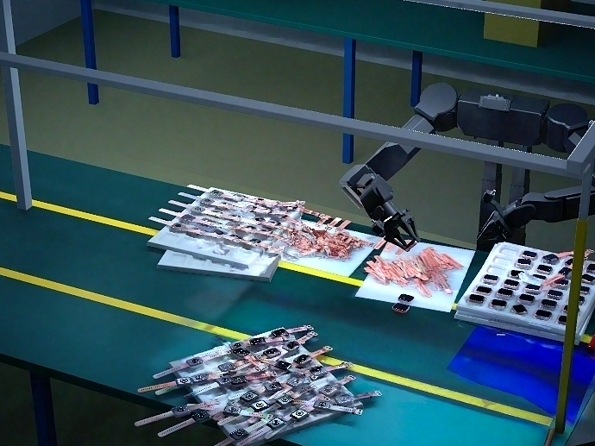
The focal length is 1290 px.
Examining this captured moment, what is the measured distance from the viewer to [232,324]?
365.7 centimetres

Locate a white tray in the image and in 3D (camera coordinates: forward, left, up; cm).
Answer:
(511, 327), at (362.0, -60.0, -29.2)

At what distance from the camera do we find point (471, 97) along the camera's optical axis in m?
3.98

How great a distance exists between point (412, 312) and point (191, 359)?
2.217 feet

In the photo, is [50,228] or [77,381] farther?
[50,228]

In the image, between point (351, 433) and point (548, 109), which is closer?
point (351, 433)

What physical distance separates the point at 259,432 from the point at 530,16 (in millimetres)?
1323

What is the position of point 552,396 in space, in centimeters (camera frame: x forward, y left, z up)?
(335.4, -66.1, -45.0)

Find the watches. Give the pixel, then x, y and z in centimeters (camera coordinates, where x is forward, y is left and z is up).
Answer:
[278,398], at (330.6, 4.7, -44.8)

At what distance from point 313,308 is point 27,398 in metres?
1.29

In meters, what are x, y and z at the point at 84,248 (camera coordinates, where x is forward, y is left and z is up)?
(4.045, 0.667, -0.081)

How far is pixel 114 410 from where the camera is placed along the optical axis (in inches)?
174.28

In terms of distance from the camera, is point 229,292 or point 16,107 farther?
point 16,107

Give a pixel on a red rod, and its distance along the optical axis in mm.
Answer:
(592, 342), 3537 mm

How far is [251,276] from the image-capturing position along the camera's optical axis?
3.87 metres

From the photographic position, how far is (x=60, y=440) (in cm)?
428.0

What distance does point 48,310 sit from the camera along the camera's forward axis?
3727 mm

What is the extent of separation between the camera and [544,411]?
10.823ft

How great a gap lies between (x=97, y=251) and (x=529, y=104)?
140.9cm

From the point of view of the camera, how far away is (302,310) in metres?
3.73
